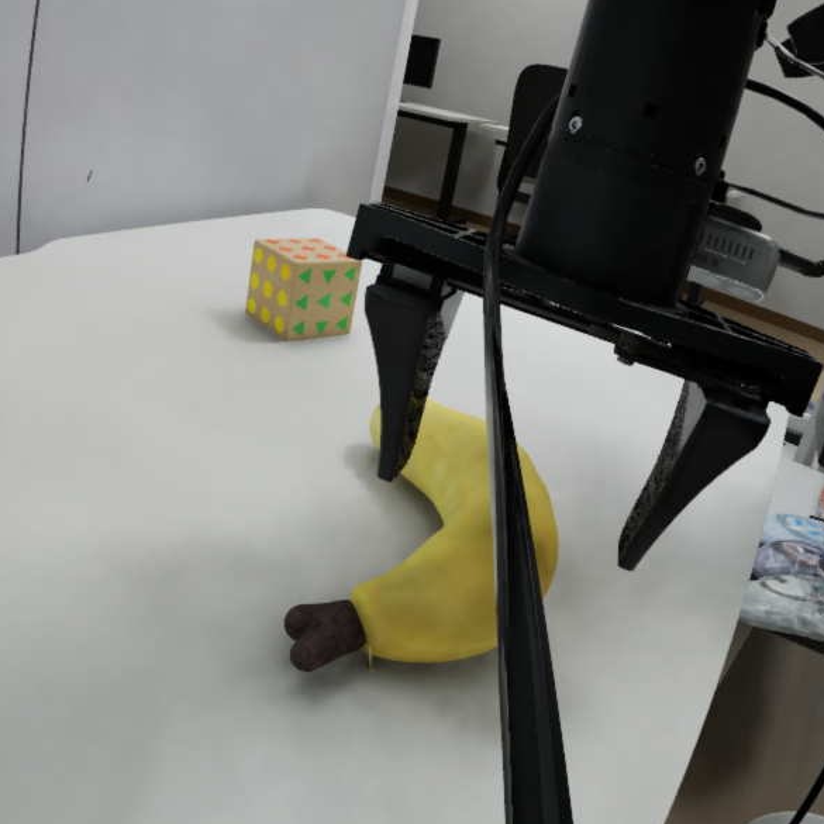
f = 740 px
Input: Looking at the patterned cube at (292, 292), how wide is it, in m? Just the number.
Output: 0.077
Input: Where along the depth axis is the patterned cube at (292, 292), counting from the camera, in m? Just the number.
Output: 0.484
